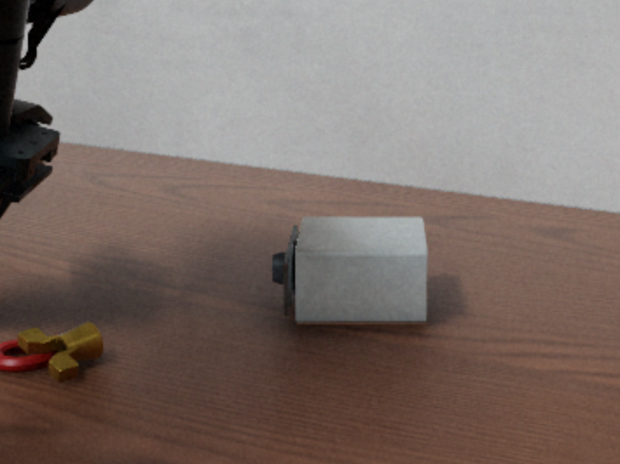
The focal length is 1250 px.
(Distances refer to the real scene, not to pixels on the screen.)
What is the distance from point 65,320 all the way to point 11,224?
24.3 cm

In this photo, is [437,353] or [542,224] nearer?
[437,353]

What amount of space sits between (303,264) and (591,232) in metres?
0.299

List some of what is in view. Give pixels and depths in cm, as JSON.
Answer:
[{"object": "cistern", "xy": [392, 278], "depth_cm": 72.2}, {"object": "nut", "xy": [30, 342], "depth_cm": 67.0}]

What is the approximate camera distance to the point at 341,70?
1.098 m

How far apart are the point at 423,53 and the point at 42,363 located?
499mm

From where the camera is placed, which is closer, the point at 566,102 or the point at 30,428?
the point at 30,428

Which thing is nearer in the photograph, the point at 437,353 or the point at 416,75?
the point at 437,353

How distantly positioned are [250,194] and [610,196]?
301 mm

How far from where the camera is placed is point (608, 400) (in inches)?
24.32

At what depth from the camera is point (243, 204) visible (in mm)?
1025

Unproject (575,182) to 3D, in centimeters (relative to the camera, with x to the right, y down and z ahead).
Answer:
(21.6, -4.0, 100.2)

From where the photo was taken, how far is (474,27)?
1.019 metres

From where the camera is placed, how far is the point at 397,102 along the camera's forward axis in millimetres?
1075

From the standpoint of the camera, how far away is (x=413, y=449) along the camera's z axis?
568 mm

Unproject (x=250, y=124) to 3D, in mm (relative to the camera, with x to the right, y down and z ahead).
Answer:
(-55, -100, 1164)

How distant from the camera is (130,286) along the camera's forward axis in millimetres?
813

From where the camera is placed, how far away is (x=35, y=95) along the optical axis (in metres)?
1.301
